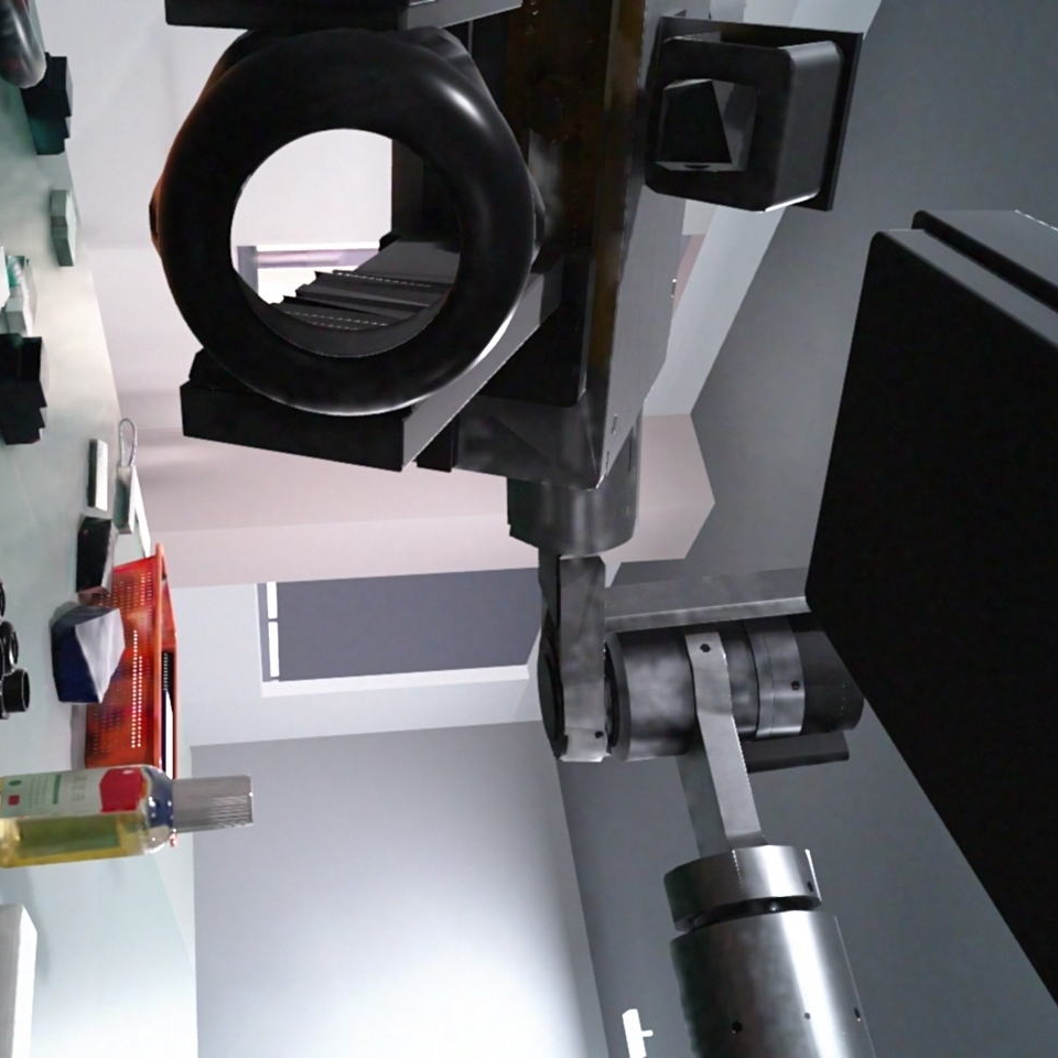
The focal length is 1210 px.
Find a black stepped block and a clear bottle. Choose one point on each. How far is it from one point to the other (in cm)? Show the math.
Black stepped block: pixel (54, 93), depth ≈ 128.0 cm
Clear bottle: pixel (112, 824), depth ≈ 94.7 cm
Gap in the image plane ≈ 70.6 cm
Depth gap = 128.0 − 94.7 = 33.3 cm
Distance = √(gap in the image plane² + depth gap²) = √(70.6² + 33.3²) = 78.1 cm
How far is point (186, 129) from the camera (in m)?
0.116
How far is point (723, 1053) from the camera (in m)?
0.444
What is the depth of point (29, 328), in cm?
116.0
